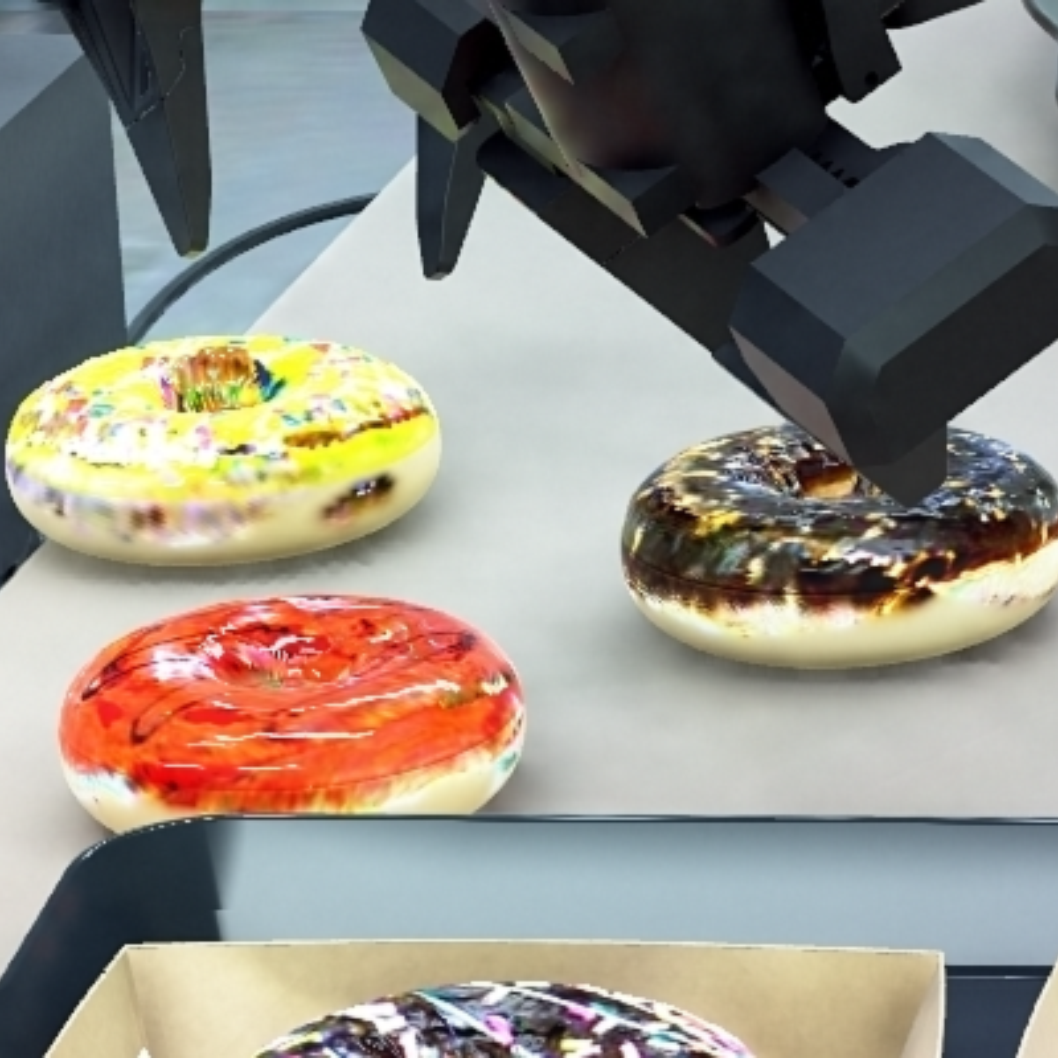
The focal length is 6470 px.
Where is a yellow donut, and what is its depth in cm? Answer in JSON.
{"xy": [107, 466], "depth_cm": 142.5}
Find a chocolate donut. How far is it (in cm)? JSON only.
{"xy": [715, 564], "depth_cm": 134.0}
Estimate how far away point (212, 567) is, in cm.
143.7
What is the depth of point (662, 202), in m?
1.247
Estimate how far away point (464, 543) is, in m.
1.443
